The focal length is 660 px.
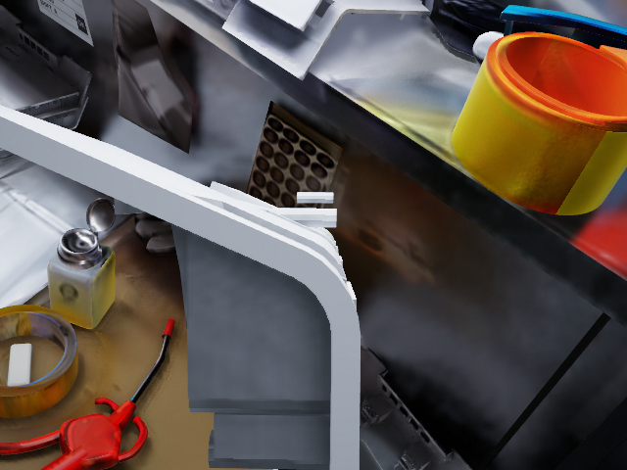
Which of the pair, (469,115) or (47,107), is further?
(47,107)

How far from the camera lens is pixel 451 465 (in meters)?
0.637

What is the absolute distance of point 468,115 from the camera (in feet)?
1.115

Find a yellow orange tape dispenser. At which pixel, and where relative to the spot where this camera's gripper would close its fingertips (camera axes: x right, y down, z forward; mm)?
(575,117), offset (116, -90, 193)

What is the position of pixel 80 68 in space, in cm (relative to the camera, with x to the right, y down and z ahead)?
(-28.3, -20.3, 80.3)

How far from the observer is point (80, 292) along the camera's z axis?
2.153ft

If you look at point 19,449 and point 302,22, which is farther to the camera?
point 19,449

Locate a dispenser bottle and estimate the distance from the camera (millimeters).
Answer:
[75, 299], 666 millimeters

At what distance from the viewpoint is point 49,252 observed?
73.4 centimetres

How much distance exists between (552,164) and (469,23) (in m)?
0.147

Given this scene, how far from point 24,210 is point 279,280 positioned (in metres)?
0.780

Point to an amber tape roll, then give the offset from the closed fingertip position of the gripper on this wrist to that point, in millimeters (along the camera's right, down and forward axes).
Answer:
[68, 366], offset (-235, 87, 519)

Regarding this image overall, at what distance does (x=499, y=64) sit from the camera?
12.56 inches

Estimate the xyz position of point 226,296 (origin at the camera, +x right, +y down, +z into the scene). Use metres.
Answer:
(-0.008, 0.006, 0.062)

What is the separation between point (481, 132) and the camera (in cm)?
32.9

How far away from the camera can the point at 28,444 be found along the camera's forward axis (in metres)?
0.587

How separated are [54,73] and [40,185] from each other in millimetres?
140

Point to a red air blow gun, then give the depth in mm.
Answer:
[79,437], 593 mm

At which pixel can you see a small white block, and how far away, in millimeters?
[20,357], 649 millimeters

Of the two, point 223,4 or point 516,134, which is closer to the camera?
point 516,134

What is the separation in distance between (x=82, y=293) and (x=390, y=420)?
0.338 m

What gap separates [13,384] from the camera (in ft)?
2.061
